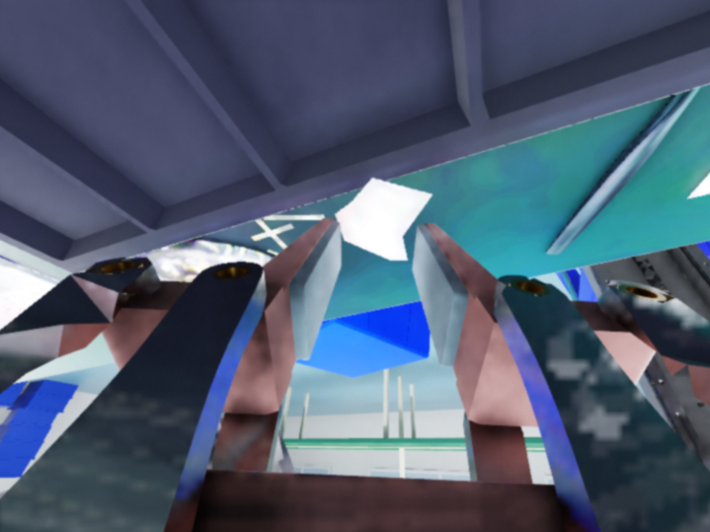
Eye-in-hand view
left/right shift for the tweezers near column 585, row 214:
13 centimeters right.
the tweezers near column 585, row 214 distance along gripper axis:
7 centimeters.
